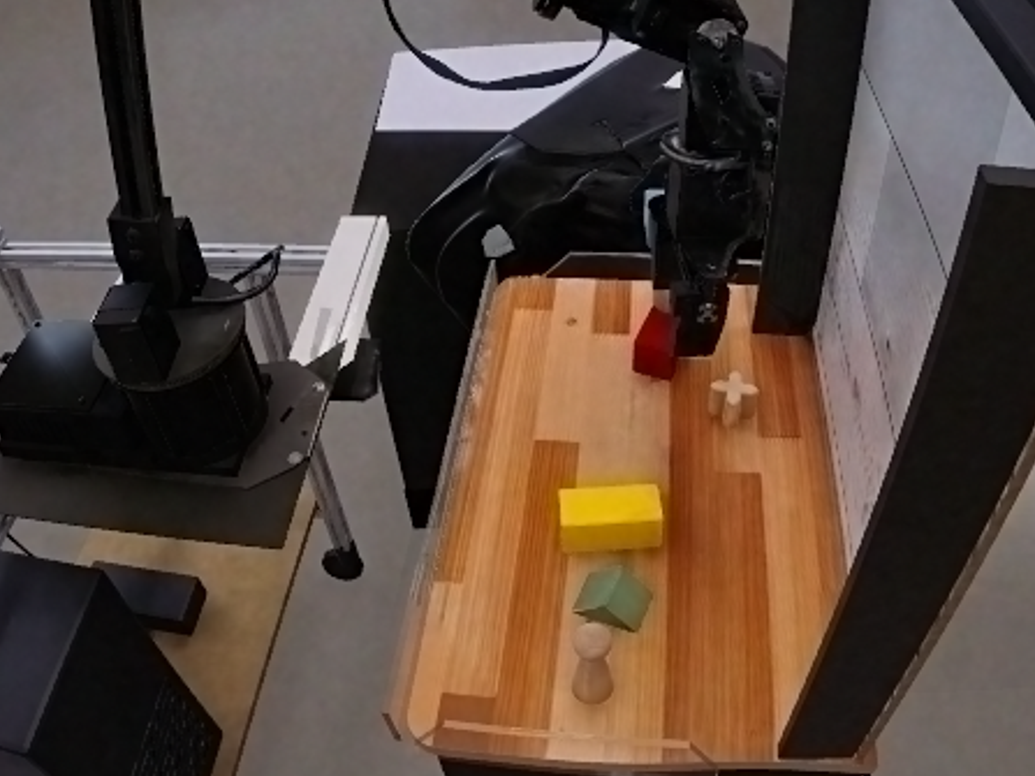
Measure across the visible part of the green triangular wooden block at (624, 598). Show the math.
True span ~ 3.9 cm
Opposite edges: (583, 584), (648, 606)
Apparent span = sqrt((648 - 583)**2 + (606 - 584)**2) = 69 px
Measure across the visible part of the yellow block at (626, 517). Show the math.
True span ~ 6.0 cm
Opposite edges: (560, 521), (662, 515)
Apparent span = sqrt((662 - 560)**2 + (521 - 515)**2) = 102 px
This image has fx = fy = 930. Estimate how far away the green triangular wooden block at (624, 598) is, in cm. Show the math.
Depth = focal length * true span / apparent span = 930 * 3.9 / 69 = 52.6 cm
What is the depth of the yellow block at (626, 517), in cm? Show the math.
Depth = focal length * true span / apparent span = 930 * 6.0 / 102 = 54.7 cm
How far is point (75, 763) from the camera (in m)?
0.56
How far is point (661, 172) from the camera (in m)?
0.82
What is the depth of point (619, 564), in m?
0.54
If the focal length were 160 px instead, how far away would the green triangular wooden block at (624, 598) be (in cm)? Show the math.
Depth = focal length * true span / apparent span = 160 * 3.9 / 69 = 9.0 cm
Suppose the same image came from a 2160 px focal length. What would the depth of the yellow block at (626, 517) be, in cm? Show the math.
Depth = focal length * true span / apparent span = 2160 * 6.0 / 102 = 127.1 cm
